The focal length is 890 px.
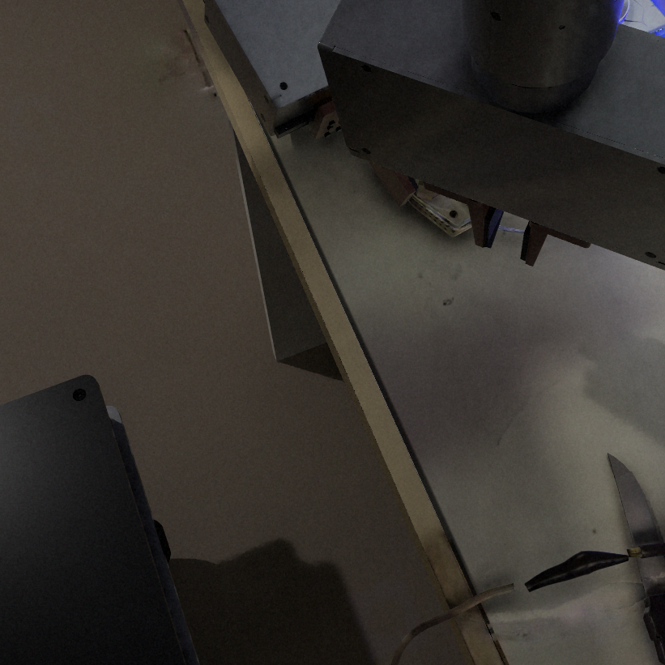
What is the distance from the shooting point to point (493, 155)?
32.6cm

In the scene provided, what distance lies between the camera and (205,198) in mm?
1415

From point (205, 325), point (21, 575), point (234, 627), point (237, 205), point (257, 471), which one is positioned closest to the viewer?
point (21, 575)

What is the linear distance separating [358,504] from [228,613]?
0.22m

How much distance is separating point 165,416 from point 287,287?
0.30 metres

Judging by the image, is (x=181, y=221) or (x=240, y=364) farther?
(x=181, y=221)

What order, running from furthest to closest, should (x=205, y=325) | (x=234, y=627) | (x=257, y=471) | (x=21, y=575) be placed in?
(x=205, y=325) > (x=257, y=471) > (x=234, y=627) > (x=21, y=575)

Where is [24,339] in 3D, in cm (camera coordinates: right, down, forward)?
(-45.1, 1.0, 131.9)

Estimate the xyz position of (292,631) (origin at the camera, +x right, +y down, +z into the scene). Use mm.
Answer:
(-51, 382, 1145)

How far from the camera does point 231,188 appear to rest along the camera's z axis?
142.2 centimetres

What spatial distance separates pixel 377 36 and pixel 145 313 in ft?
3.51

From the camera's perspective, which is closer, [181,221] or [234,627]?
[234,627]

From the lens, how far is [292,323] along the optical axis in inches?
47.50

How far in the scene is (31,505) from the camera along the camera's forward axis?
823 millimetres

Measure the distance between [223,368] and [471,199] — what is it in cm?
94.5

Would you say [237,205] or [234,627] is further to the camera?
[237,205]

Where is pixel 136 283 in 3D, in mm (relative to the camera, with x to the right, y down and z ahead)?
(-297, -75, 1355)

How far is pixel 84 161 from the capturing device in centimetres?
144.7

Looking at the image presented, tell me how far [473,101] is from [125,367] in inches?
42.05

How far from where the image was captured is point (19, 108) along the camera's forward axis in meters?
1.49

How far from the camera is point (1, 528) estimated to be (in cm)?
81.5

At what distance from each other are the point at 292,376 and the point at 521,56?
1049 millimetres

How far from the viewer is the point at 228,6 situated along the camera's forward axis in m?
0.50
